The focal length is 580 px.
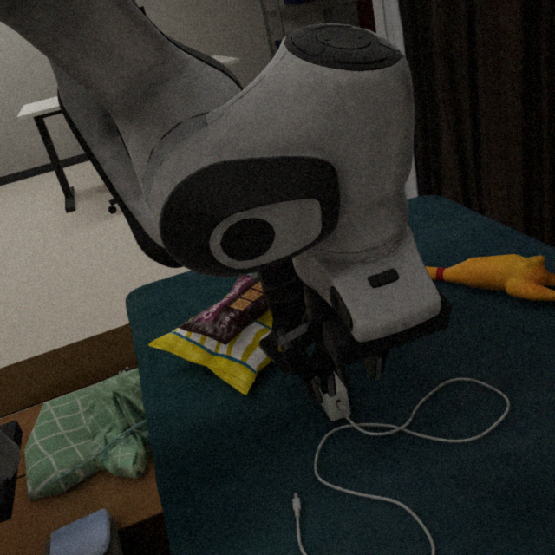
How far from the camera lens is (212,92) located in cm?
37.3

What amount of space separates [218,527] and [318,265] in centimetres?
35.1

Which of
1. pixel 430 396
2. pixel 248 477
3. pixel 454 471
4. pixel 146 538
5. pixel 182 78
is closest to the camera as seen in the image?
pixel 182 78

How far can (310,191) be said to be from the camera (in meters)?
0.33

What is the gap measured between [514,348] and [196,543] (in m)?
0.47

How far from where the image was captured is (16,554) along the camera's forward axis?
0.90 meters

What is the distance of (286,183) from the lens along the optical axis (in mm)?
326

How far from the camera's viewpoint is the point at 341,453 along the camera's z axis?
666 mm

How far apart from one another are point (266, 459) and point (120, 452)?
41.1cm

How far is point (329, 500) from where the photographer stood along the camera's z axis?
2.003ft

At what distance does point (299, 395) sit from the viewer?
77.6 cm

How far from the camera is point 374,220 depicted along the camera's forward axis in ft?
1.26

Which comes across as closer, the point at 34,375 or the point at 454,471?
the point at 454,471

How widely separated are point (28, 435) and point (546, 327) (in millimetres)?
975

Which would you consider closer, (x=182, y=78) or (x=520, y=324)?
(x=182, y=78)

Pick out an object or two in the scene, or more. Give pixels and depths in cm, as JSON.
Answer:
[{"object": "yellow rubber chicken", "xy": [530, 270], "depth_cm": 84.4}, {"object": "white usb cable", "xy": [484, 434], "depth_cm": 64.2}, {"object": "checked cloth", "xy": [68, 457], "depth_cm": 101.6}]

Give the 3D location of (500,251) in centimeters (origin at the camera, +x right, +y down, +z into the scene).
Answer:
(38.7, -4.6, 100.7)

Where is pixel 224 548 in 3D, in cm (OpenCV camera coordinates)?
(-5.4, 27.3, 58.6)
